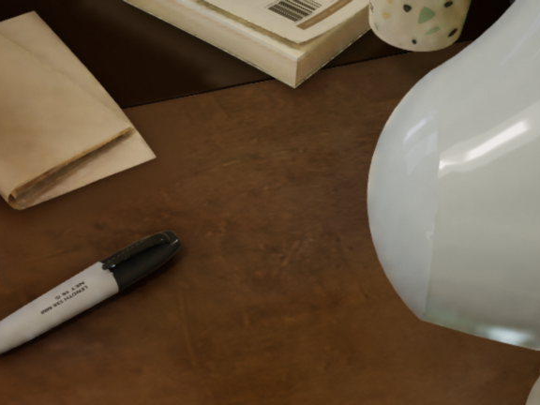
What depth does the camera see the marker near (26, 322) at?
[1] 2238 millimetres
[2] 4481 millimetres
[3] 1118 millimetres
3
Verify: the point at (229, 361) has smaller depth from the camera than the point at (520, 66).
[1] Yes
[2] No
2
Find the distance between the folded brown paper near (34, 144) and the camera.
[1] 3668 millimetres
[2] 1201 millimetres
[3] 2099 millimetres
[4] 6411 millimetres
2
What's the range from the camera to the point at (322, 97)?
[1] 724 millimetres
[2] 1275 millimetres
2
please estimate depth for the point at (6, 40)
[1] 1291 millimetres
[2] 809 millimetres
1
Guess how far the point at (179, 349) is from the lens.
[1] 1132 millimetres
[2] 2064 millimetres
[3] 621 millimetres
1
